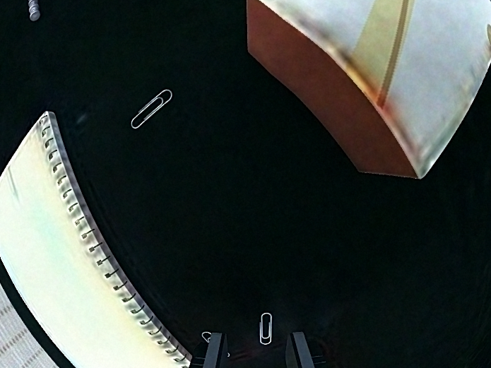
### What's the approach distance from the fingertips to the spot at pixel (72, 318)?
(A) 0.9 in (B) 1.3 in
(A)

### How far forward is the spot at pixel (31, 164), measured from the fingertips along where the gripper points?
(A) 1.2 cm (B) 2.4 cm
(B)

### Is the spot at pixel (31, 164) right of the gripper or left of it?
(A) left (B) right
(A)

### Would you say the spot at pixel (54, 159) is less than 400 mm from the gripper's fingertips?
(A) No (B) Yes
(B)

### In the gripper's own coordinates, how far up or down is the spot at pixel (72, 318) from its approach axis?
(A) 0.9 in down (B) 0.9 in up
(A)

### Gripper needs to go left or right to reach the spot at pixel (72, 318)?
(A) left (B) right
(A)

